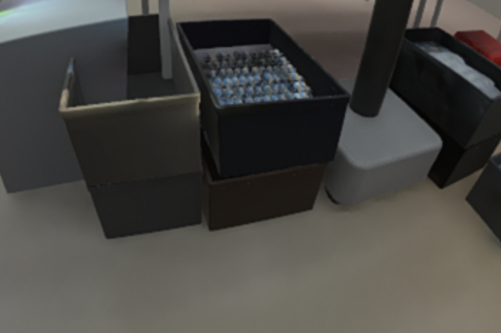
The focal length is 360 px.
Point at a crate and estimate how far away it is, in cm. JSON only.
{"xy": [171, 209], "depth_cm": 112.4}
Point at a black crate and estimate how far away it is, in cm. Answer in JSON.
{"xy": [454, 97], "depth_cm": 120.9}
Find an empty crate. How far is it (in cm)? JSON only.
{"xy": [158, 145], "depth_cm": 92.9}
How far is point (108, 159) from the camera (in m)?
0.918
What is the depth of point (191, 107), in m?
0.879
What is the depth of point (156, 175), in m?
0.998
